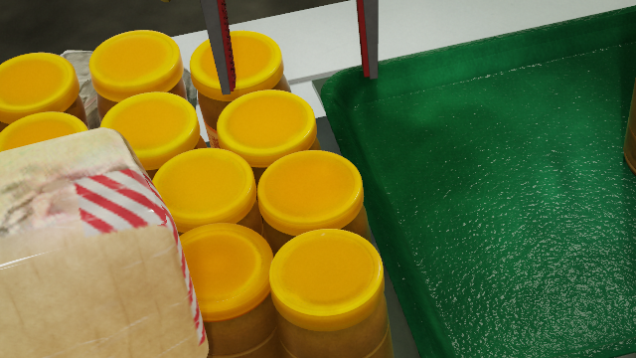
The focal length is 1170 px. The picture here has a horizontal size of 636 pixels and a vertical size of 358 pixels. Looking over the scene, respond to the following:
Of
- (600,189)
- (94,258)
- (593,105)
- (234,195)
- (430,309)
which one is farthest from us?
(593,105)

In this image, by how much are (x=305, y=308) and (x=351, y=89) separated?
1.019 ft

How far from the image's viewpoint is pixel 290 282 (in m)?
0.590

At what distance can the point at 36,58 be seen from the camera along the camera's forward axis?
74.8 cm

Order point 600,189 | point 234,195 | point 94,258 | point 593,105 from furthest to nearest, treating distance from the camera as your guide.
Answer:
point 593,105 > point 600,189 > point 234,195 > point 94,258

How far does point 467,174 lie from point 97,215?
35.3cm

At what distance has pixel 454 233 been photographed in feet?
2.490

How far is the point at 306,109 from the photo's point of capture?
691mm

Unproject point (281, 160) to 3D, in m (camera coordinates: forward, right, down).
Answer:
(0.661, -0.020, -0.010)

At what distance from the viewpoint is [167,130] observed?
2.250 feet

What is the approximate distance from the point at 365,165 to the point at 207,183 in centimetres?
17.5

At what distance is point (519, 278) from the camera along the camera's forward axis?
2.383ft

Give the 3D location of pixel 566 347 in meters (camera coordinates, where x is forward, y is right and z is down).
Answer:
(0.686, 0.146, 0.099)

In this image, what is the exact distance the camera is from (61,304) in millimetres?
508

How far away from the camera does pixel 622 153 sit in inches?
31.39

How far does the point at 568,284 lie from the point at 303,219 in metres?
0.192

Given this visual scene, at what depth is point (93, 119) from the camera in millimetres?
828

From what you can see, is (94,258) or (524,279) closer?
(94,258)

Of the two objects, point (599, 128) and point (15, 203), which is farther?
point (599, 128)

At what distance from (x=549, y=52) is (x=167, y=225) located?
1.490 feet

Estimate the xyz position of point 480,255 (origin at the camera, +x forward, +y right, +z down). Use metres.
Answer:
(0.743, 0.103, 0.048)

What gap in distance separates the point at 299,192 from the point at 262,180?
0.077 feet

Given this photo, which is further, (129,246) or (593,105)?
(593,105)
